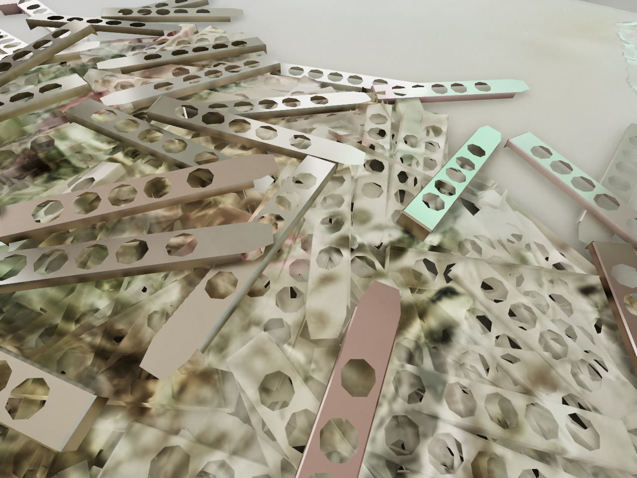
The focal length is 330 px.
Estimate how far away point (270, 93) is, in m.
0.227
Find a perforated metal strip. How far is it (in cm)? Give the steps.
Position in the image: (353, 155)
Edge pixels: (149, 107), (364, 160)
Size in pixels = sqrt((364 - 149)^2 + (160 - 107)^2) = 221 px
True size ≈ 11.8 cm
Distance from the camera = focal length * true size / size in pixels = 330 * 11.8 / 221 = 17.6 cm
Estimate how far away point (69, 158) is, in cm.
18.5
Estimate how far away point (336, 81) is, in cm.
25.3
